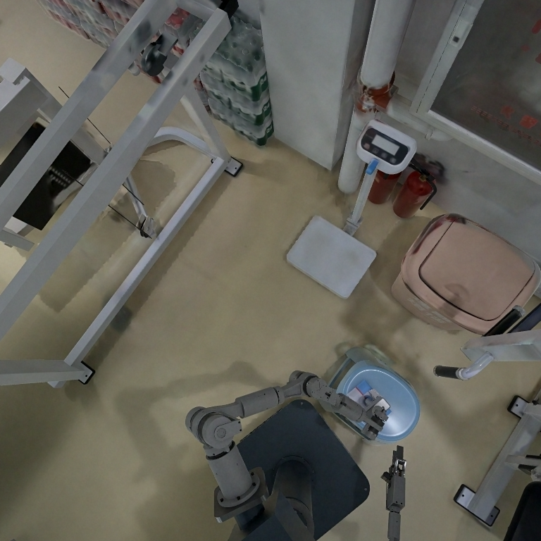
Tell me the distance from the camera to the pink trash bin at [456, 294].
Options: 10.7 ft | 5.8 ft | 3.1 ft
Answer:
5.8 ft
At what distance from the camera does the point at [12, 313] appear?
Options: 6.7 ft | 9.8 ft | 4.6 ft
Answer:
4.6 ft
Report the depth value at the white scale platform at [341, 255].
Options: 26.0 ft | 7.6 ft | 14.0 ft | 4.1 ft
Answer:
7.6 ft
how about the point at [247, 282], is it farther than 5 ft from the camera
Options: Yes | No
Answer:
Yes
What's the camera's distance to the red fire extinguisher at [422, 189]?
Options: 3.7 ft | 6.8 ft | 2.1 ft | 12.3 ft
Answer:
6.8 ft
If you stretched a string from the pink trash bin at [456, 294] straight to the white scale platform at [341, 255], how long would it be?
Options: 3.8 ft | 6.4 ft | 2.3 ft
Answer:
2.3 ft
